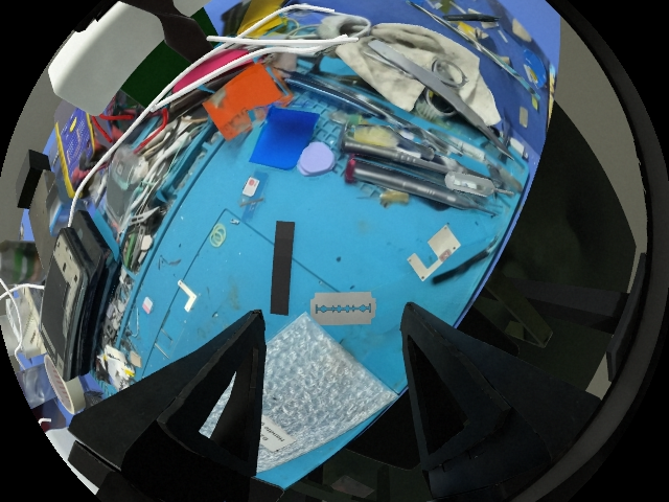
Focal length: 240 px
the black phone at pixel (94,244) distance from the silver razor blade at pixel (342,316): 209 mm
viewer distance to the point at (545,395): 27 mm
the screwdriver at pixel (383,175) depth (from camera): 136 mm
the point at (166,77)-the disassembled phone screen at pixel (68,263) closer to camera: the disassembled phone screen at pixel (68,263)
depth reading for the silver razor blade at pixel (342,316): 146 mm
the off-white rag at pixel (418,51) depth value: 122 mm
